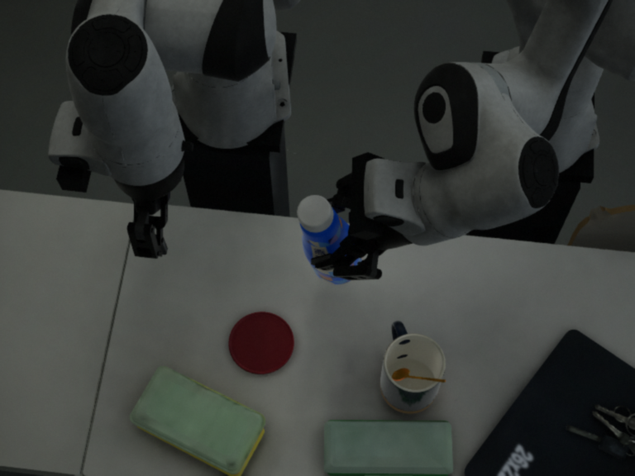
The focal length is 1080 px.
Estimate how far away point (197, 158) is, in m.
1.632
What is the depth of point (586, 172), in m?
1.568
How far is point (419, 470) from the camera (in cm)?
137.2
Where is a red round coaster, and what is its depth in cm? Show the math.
Location: (253, 335)
Endpoints: (228, 342), (294, 342)
Span in pixels = 294 - 228 = 66 px
Actual span: about 9.0 cm
Distance from the camera = focal length * actual span / span in pixels = 1080 * 9.0 / 66 = 147.3 cm
